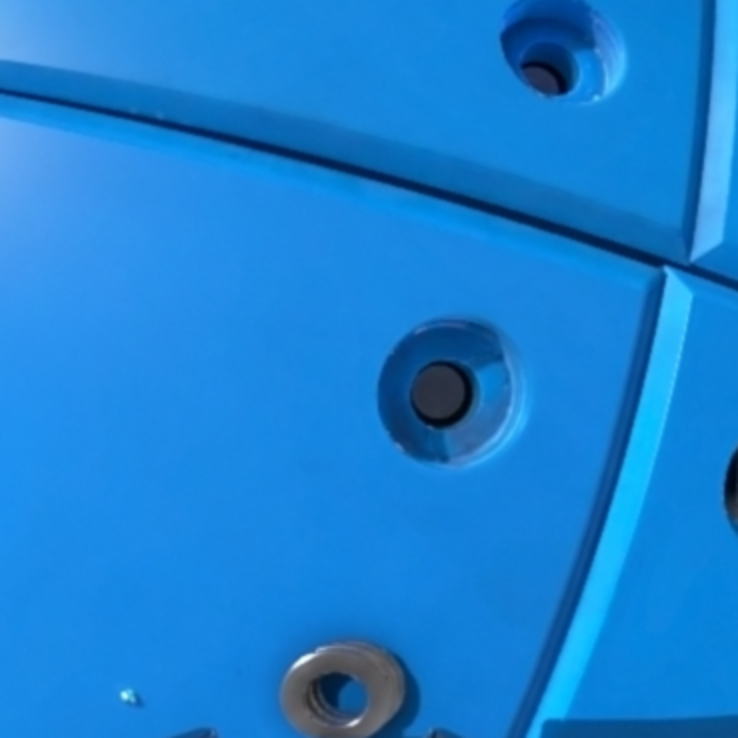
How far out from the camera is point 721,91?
0.178 m

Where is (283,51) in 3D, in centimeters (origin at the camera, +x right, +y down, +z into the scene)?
(-2.5, -9.3, 17.3)

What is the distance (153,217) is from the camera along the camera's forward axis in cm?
17.2

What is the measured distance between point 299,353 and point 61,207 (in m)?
0.084

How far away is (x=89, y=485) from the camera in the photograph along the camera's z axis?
0.169 meters

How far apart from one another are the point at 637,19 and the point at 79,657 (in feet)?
0.866

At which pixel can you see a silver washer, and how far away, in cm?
[297,687], 15.9 cm

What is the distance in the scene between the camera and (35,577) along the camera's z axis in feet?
0.553

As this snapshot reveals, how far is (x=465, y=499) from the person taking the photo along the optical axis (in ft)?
0.558

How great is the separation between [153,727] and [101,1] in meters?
0.229

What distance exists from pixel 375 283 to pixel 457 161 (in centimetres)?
4.2

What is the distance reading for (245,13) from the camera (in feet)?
0.568

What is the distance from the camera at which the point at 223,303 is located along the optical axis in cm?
17.1

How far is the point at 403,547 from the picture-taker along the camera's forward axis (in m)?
0.170

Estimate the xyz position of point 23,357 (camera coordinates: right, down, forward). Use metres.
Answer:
(-0.101, -0.002, 0.170)
